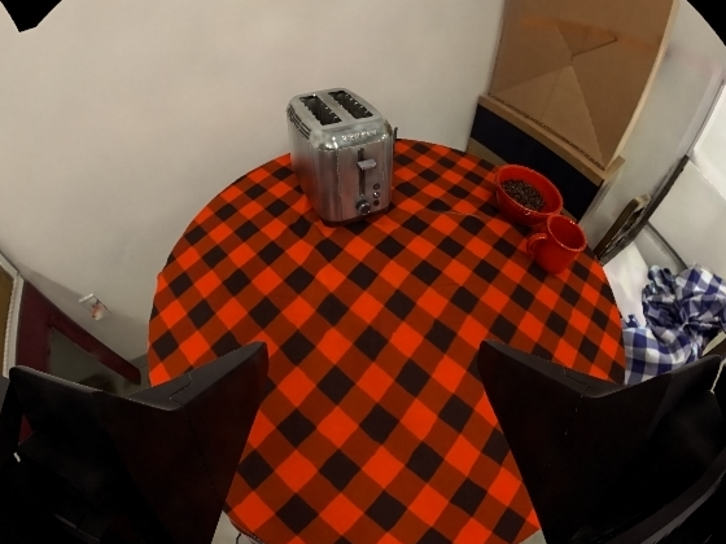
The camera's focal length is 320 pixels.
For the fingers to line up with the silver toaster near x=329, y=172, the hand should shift 0.038 meters left.
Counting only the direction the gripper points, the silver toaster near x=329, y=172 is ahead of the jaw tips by 0.419 meters.
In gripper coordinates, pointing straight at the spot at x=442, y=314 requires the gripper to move down.
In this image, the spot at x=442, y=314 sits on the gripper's right.
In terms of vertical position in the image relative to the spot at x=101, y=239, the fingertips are further down.
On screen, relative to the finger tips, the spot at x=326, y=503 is lower.
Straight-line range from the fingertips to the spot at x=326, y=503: 0.339 meters.
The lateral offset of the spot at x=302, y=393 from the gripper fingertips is 0.069 meters left.
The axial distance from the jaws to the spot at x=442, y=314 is 0.355 meters.
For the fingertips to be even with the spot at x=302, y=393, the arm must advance 0.260 meters.
